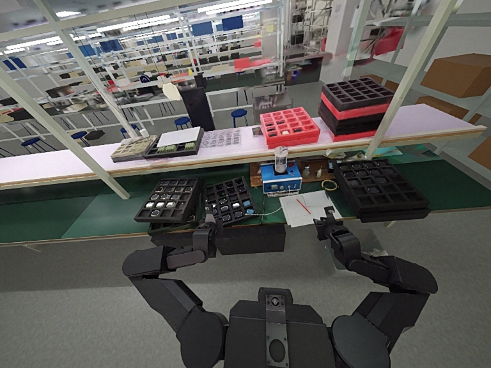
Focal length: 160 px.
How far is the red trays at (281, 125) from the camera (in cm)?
105.8
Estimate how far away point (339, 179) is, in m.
0.954
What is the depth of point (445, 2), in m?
0.529
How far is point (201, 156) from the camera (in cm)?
107.5
